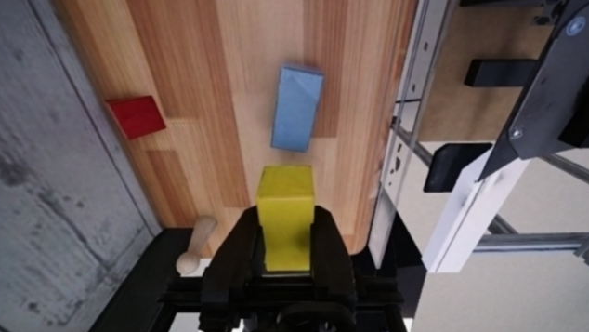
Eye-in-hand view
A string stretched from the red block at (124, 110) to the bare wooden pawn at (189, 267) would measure 14.4 centimetres.
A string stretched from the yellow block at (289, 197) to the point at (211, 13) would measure 13.9 centimetres.
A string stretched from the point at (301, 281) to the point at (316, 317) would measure 2.0 centimetres.
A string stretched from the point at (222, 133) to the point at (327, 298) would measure 15.7 centimetres.
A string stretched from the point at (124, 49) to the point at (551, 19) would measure 32.3 centimetres.
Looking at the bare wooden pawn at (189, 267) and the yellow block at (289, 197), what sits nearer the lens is the yellow block.
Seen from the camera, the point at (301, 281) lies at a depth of 9.5 centimetres.
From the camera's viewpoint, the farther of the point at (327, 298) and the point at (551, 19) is the point at (551, 19).
